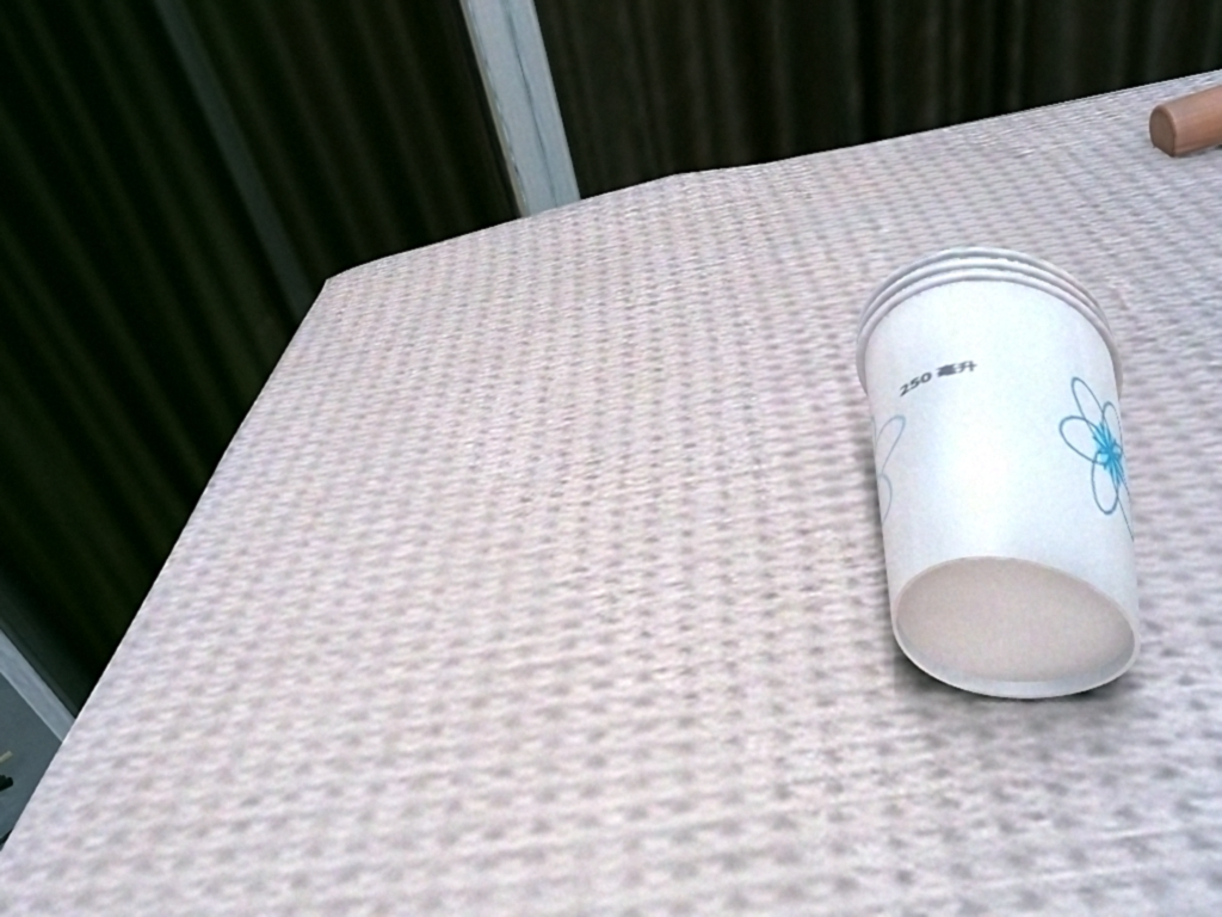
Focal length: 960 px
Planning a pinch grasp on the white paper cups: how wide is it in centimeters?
Roughly 5.5 centimeters.
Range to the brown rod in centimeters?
Roughly 41.6 centimeters.
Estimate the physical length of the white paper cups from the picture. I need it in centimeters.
Roughly 11.5 centimeters.
